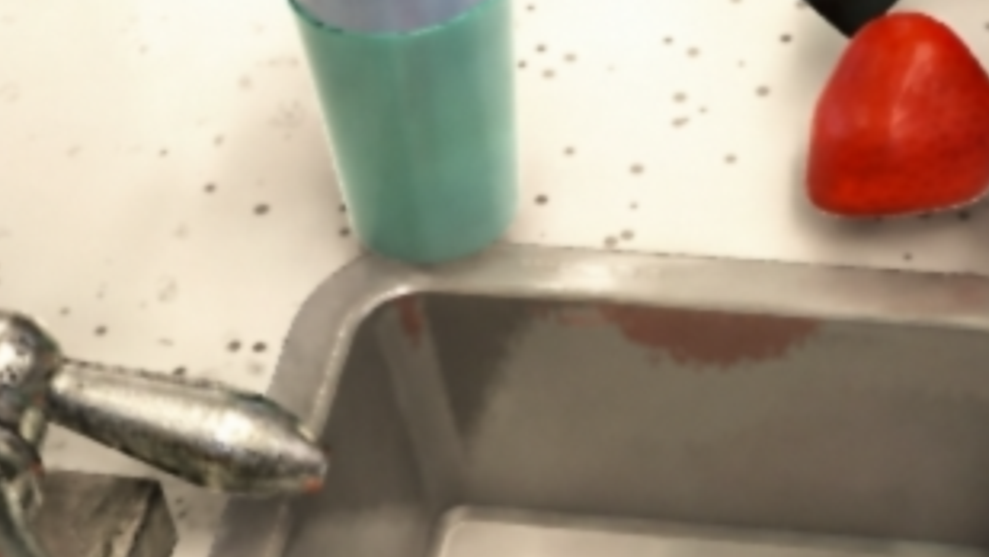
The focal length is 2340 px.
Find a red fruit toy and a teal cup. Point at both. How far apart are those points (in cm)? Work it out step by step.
Red fruit toy: at (923, 142), depth: about 49.0 cm
Teal cup: at (398, 158), depth: about 48.6 cm
Gap in the image plane: about 10.9 cm
Depth gap = 49.0 - 48.6 = 0.4 cm
Straight-line distance = sqrt(gap in the image plane^2 + depth gap^2) = sqrt(10.9^2 + 0.4^2) = 10.9 cm
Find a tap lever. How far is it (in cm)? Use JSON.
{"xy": [104, 401], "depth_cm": 43.5}
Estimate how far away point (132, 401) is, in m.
0.44
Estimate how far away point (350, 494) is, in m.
0.49
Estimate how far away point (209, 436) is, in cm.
43.5
